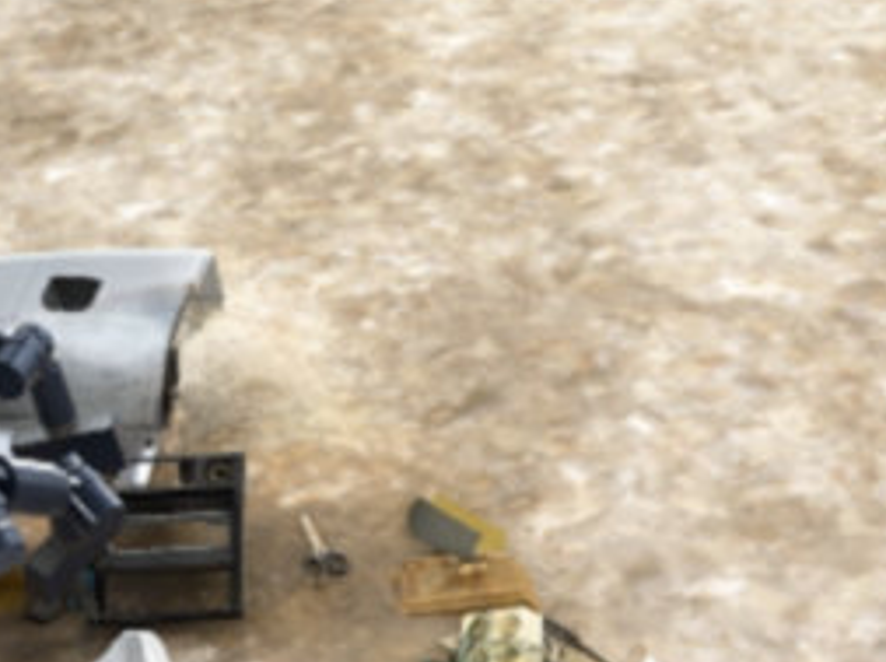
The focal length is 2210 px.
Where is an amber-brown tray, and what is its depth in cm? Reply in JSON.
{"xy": [478, 590], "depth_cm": 323.6}
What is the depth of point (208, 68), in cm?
467.5
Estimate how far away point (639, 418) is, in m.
3.56
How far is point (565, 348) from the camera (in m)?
3.73
